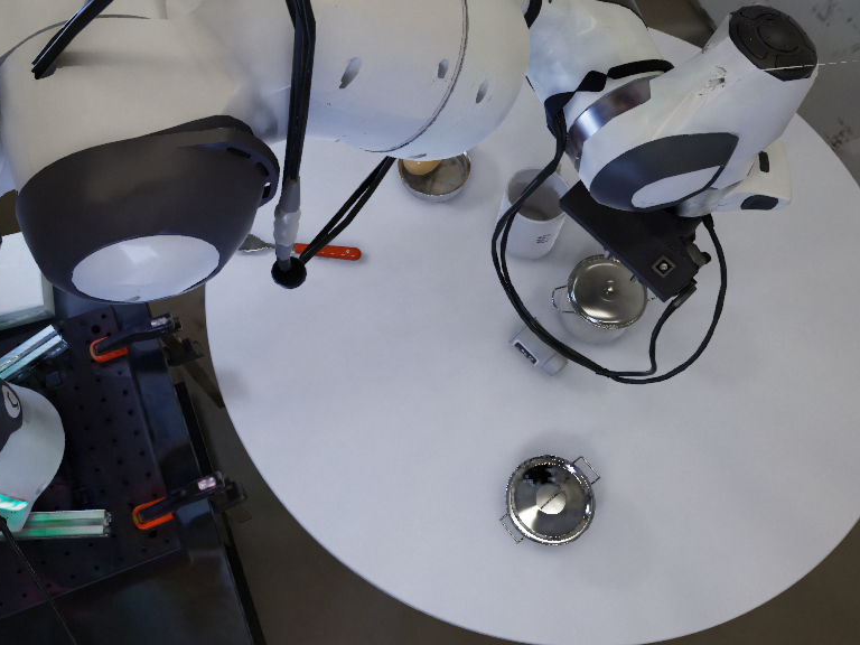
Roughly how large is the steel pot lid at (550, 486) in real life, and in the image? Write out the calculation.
Physical size ≈ 10.0 cm
Edges: (550, 454), (550, 545)
Size in pixels = 545 − 454 = 91 px
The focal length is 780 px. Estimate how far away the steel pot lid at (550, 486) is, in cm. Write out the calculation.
Depth = focal length × physical size / size in pixels = 780 × 10.0 / 91 = 85.7 cm
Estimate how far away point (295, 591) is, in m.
1.562
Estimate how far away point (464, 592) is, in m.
0.867
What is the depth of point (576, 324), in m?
0.961
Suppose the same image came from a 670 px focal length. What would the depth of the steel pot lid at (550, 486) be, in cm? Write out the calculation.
Depth = focal length × physical size / size in pixels = 670 × 10.0 / 91 = 73.6 cm
